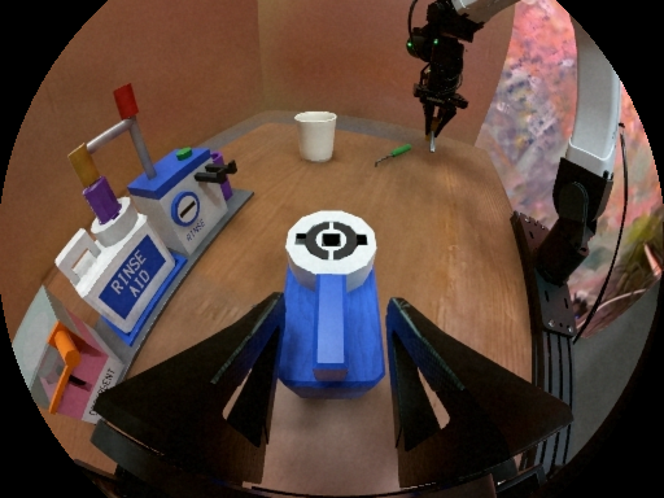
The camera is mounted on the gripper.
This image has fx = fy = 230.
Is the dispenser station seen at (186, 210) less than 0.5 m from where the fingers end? Yes.
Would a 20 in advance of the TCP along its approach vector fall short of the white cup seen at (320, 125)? No.
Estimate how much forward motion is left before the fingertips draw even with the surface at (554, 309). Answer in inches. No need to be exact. ~2 in.
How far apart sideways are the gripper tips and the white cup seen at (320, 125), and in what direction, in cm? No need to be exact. Left by 3 cm.
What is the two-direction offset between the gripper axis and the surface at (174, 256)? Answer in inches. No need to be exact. Left by 8 in / down by 2 in.
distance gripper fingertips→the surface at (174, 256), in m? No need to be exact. ~0.24 m.
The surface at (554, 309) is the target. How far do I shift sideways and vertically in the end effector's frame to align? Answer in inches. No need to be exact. Right by 10 in / down by 3 in.
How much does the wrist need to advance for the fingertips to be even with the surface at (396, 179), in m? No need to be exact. ~0.32 m.
